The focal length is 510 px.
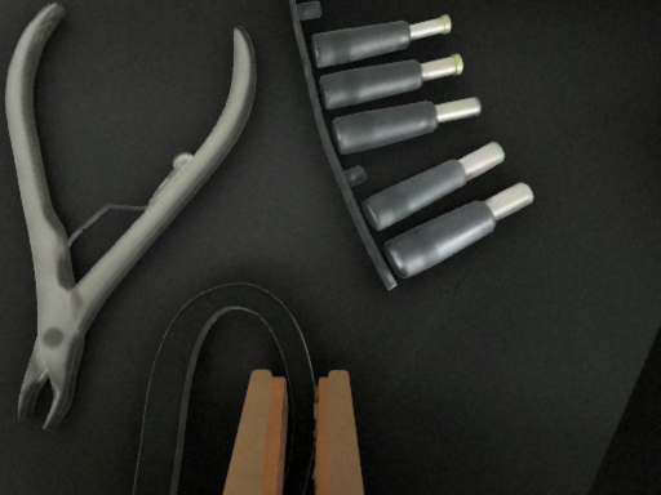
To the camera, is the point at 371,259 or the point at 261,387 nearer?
the point at 261,387

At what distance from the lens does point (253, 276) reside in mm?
135

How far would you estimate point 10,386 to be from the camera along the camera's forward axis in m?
0.129

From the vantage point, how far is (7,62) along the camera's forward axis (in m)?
0.148

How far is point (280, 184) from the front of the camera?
0.462 feet

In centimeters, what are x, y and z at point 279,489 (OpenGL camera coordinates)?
(-1.0, -4.6, -9.7)

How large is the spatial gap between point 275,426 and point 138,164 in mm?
83

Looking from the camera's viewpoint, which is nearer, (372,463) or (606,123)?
(372,463)

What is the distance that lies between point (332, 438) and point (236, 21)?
0.121 metres

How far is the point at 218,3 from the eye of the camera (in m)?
0.153

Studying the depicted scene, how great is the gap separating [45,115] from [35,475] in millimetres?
96

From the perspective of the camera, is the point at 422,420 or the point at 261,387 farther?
the point at 422,420

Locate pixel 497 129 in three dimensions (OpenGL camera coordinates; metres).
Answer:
(0.048, 0.034, -0.145)

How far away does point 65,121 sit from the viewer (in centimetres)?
14.4

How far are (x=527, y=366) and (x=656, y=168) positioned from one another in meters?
0.068

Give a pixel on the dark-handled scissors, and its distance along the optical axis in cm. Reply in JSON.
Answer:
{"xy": [176, 377], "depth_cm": 11.1}

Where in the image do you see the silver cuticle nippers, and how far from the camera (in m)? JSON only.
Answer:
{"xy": [63, 321], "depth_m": 0.127}

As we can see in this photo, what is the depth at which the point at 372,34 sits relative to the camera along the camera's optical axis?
0.461 feet

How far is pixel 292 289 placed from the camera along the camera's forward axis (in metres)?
0.134
